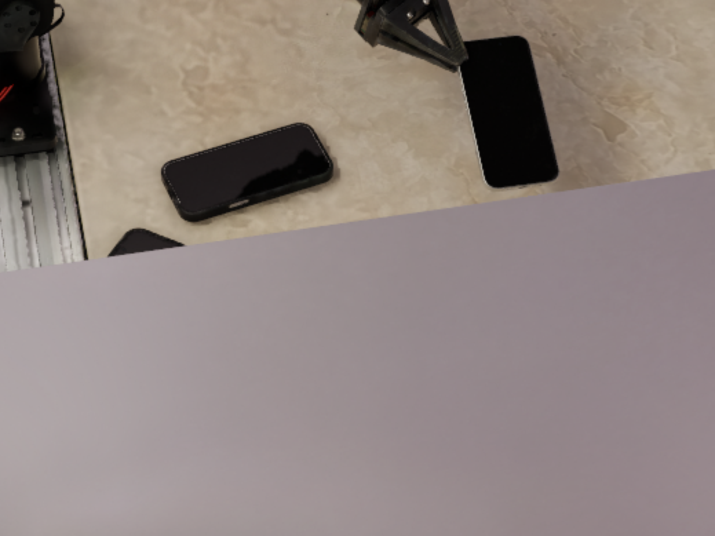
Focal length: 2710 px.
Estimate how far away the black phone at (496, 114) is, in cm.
250.2
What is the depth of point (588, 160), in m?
2.545
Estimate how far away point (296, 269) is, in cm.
134.5
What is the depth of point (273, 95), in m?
2.606
